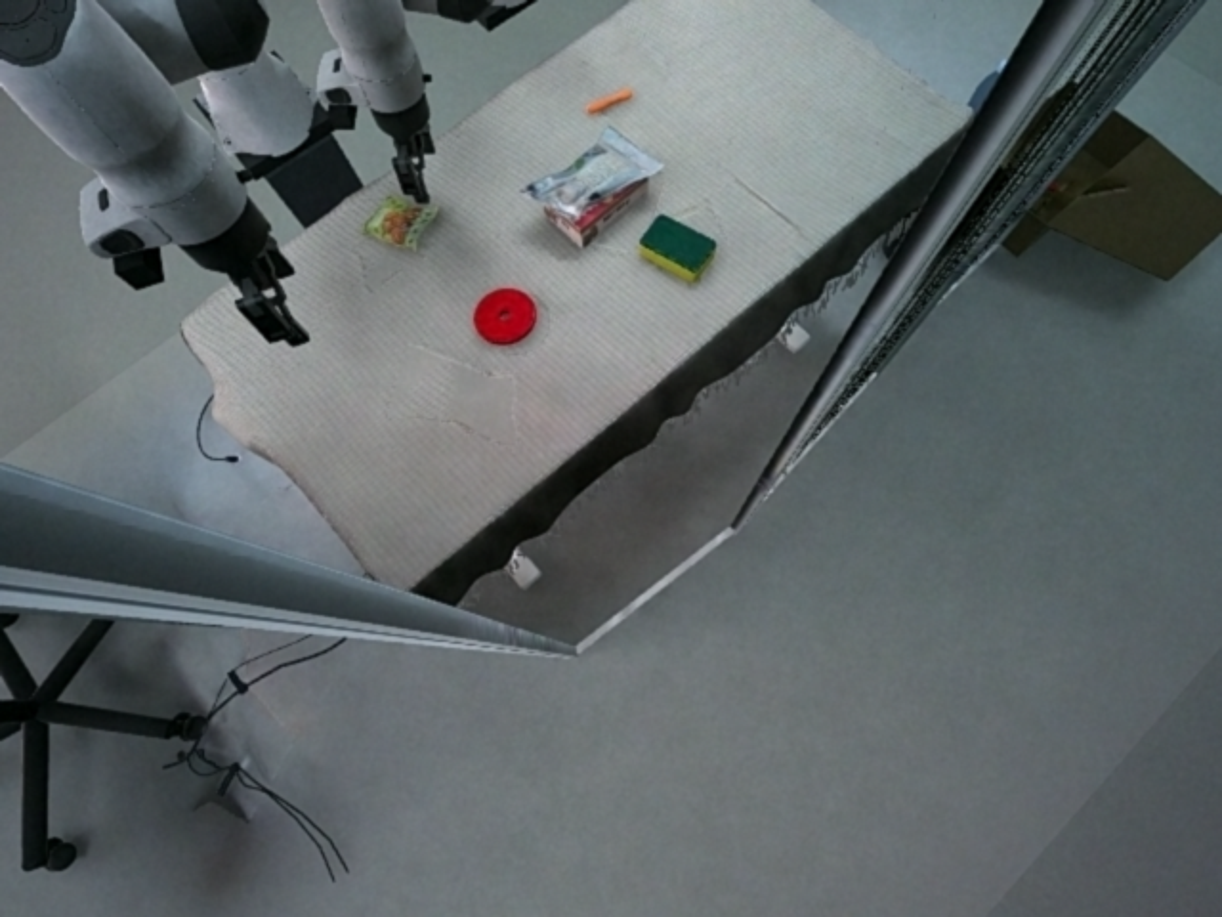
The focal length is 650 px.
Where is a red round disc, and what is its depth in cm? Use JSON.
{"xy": [503, 329], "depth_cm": 99.7}
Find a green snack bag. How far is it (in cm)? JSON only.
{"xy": [407, 220], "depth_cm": 106.3}
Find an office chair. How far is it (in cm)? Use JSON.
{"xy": [35, 747], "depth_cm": 144.4}
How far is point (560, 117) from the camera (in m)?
1.127
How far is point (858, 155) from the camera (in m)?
1.069
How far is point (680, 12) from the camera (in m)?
1.184
